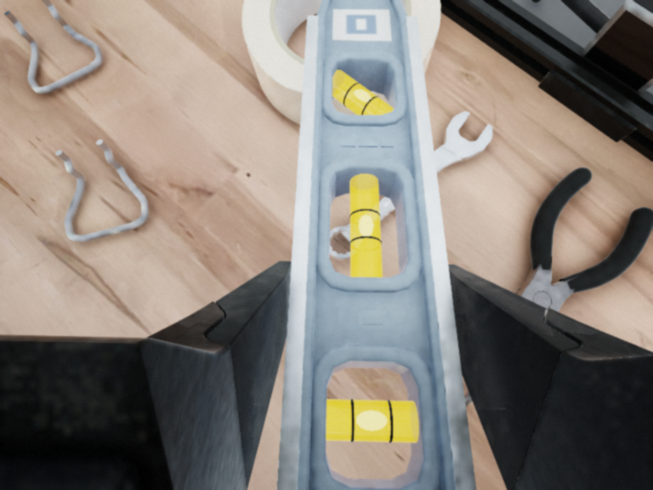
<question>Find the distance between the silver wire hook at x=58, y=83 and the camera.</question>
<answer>0.257m</answer>
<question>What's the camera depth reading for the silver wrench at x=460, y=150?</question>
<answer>0.229m</answer>
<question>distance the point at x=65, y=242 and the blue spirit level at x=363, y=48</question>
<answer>0.216m</answer>
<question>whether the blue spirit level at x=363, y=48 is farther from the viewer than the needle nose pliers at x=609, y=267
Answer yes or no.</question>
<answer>no</answer>
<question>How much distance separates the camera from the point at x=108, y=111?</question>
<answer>0.256m</answer>
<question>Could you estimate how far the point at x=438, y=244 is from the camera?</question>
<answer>0.101m</answer>
